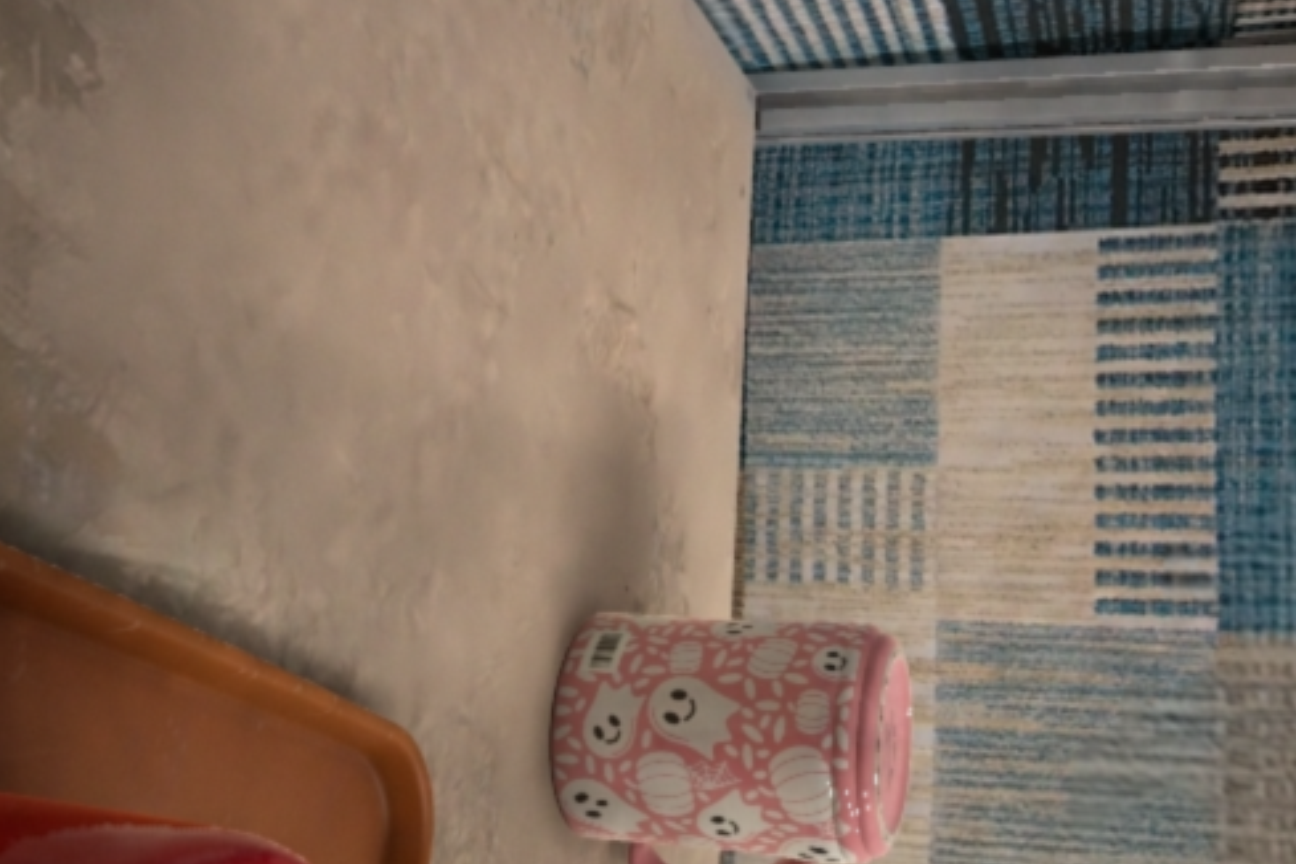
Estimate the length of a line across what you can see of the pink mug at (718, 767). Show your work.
Real size: about 13.5 cm
Endpoints: (548, 762), (908, 774)
Size in the image = sqrt((908 - 548)^2 + (774 - 762)^2) = 360 px
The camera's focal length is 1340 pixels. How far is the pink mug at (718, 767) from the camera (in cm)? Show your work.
Depth = focal length * real size / size in the image = 1340 * 13.5 / 360 = 50.2 cm
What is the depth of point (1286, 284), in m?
0.689
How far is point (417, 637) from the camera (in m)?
0.400
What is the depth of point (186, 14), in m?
0.300
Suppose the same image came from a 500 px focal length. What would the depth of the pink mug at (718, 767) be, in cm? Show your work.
Depth = focal length * real size / size in the image = 500 * 13.5 / 360 = 18.8 cm
